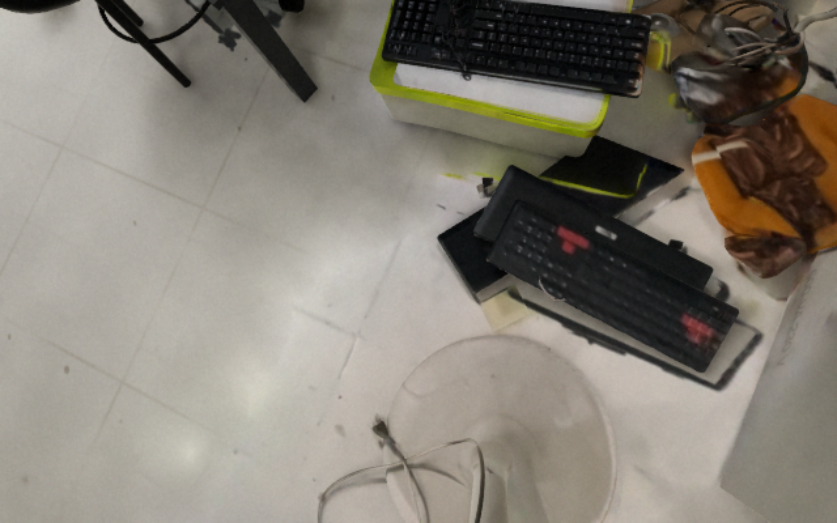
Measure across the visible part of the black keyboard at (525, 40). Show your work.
Physical size ~ 41.7 cm
Edge pixels: (389, 21), (645, 57)
Size in the image = sqrt((645 - 389)**2 + (57 - 21)**2) = 259 px
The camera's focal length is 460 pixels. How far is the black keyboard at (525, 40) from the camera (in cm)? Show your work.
Depth = focal length * physical size / size in the image = 460 * 41.7 / 259 = 74.1 cm
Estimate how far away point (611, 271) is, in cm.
80.5
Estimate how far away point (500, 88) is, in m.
0.758
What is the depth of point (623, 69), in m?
0.712
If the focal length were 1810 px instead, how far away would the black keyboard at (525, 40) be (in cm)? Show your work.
Depth = focal length * physical size / size in the image = 1810 * 41.7 / 259 = 291.4 cm
